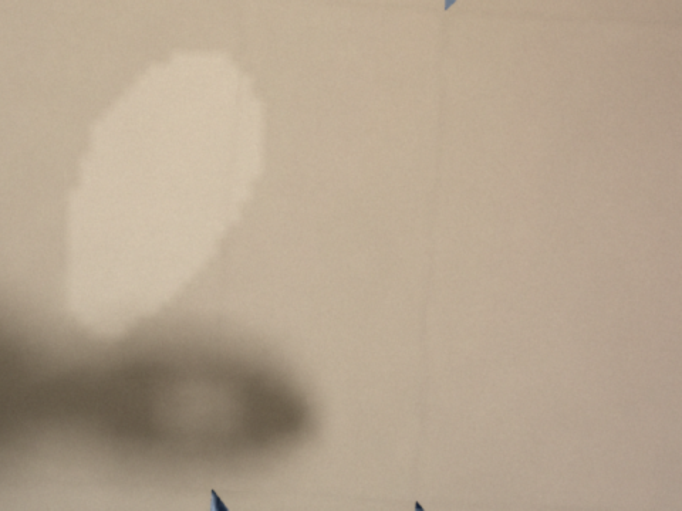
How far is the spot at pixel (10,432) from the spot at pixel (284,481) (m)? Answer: 0.097 meters
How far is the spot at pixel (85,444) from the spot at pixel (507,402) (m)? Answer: 0.149 meters
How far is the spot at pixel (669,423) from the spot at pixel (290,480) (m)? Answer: 0.135 meters
